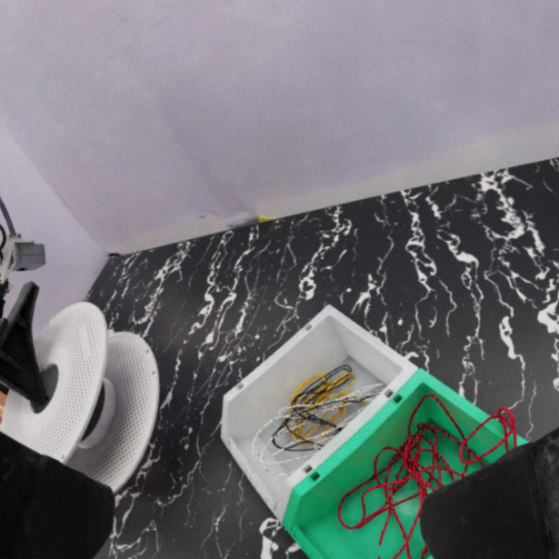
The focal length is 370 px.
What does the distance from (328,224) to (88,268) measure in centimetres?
61.7

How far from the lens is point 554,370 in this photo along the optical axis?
0.944 feet

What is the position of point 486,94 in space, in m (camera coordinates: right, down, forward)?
(0.307, -0.265, 0.434)

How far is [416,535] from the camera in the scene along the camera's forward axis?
0.827 ft

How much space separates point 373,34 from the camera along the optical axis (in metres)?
0.408

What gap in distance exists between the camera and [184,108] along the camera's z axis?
0.545 metres

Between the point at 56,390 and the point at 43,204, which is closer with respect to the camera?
the point at 56,390

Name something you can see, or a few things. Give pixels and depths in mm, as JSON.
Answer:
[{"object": "red cables", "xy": [512, 418], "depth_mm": 199}, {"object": "red cable", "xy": [424, 552], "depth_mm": 234}]

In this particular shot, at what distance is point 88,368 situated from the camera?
0.275 m

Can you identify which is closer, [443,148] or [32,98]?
[443,148]

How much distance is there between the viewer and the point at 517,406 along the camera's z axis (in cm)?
28.7

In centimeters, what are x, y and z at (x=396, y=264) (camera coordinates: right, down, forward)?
(15.5, -1.8, 47.3)

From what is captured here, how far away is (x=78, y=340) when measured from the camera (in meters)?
0.309

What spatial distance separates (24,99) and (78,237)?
362mm

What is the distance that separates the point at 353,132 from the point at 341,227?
152mm

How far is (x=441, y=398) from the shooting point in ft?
0.868

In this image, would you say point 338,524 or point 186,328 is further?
point 186,328

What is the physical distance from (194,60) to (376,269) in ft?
1.346
